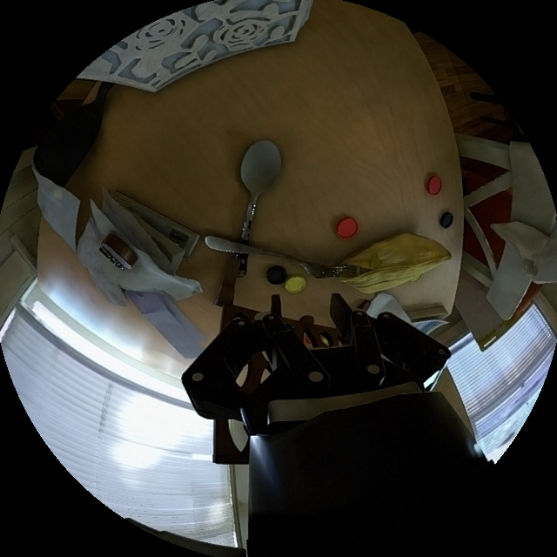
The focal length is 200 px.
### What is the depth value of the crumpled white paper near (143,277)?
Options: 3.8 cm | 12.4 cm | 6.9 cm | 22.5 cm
22.5 cm

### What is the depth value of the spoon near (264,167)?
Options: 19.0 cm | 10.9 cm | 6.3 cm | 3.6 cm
19.0 cm

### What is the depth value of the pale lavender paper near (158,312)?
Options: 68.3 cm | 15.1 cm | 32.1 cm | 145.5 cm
32.1 cm

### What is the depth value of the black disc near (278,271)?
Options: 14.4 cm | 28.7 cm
28.7 cm

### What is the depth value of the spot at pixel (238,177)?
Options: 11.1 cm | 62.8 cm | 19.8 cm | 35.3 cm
19.8 cm

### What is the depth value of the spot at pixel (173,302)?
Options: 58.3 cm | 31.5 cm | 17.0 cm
31.5 cm

